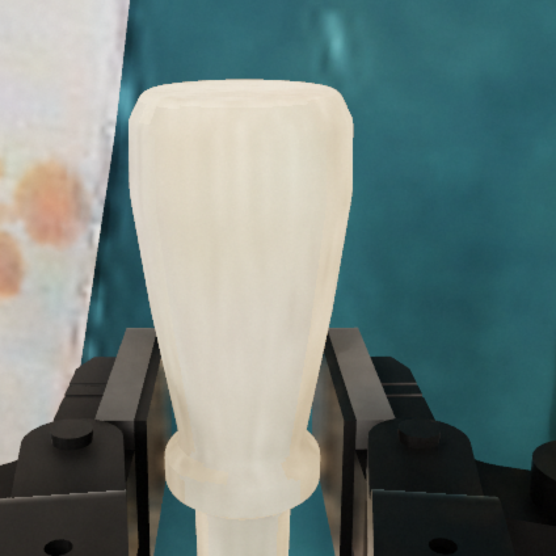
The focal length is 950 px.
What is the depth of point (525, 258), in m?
0.234
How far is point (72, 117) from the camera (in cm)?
22.2
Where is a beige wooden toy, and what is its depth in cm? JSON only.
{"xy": [260, 197], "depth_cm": 11.8}
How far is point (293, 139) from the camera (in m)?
0.117
